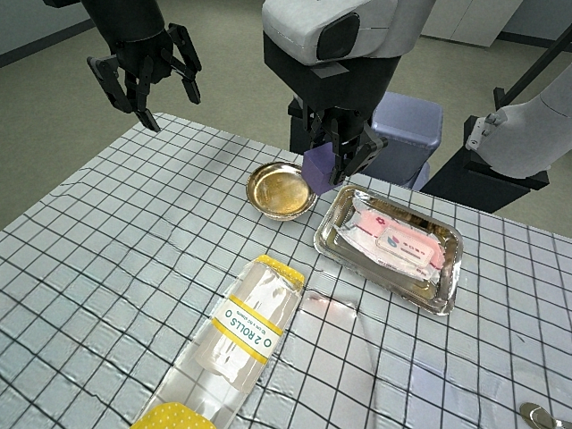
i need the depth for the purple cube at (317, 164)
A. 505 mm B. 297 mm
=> B. 297 mm
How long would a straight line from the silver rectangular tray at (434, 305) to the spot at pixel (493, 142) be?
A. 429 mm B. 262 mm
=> A. 429 mm
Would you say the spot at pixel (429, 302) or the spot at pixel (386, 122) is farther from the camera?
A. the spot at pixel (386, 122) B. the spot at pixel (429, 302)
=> A. the spot at pixel (386, 122)
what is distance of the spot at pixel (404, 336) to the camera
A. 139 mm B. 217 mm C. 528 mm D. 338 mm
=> D. 338 mm
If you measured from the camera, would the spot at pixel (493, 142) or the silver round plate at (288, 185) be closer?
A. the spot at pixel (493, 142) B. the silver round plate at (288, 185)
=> B. the silver round plate at (288, 185)
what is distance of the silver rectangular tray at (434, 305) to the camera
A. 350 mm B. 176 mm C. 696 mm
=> A. 350 mm
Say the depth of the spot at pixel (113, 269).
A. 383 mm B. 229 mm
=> A. 383 mm
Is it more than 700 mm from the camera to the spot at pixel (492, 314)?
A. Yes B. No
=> B. No
